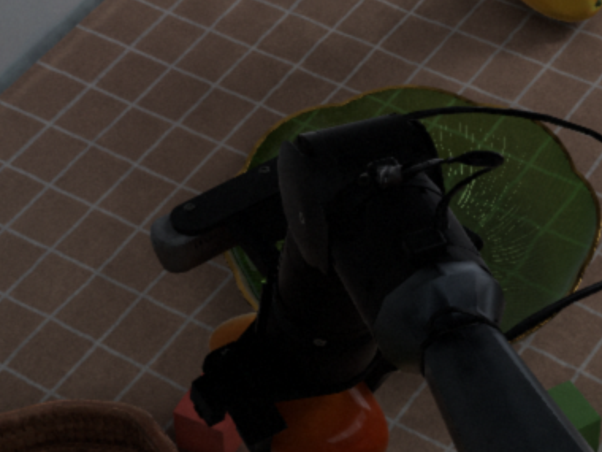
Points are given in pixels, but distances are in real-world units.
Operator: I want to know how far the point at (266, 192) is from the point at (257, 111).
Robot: 0.42 metres
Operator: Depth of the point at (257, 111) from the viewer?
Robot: 1.42 metres
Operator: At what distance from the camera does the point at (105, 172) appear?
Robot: 1.39 metres
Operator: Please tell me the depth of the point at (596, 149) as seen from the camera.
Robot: 1.38 metres
